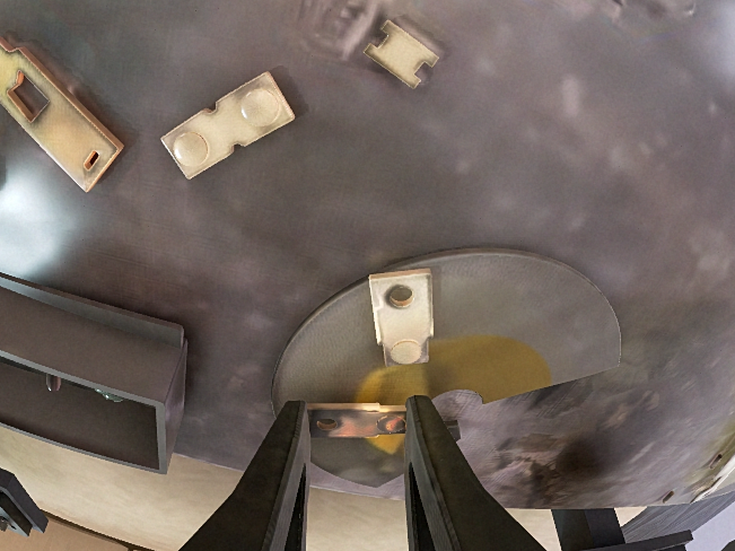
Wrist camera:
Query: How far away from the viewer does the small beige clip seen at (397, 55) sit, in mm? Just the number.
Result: 62
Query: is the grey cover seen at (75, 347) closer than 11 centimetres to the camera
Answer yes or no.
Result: yes
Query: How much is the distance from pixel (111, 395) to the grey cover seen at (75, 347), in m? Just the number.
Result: 0.018
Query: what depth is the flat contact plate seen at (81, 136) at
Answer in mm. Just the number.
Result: 65
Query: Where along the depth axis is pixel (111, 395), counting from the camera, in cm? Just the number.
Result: 9.1
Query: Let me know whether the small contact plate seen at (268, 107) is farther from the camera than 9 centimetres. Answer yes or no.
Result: no
